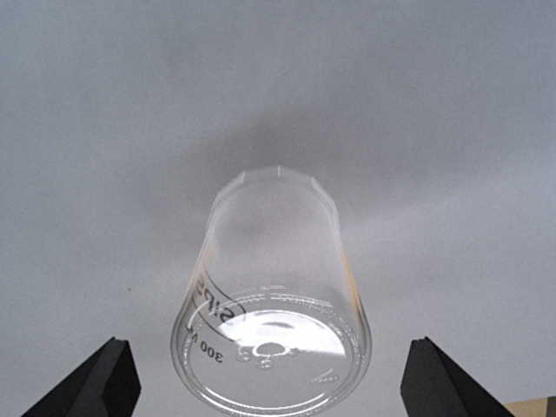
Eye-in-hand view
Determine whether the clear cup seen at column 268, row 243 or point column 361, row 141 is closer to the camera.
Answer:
the clear cup seen at column 268, row 243
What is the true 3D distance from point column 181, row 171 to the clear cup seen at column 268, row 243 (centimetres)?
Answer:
9.2 centimetres
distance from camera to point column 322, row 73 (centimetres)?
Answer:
16.5 centimetres
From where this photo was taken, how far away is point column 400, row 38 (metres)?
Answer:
0.158 metres
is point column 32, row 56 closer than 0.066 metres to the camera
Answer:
no
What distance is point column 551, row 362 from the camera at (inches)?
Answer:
10.1 inches
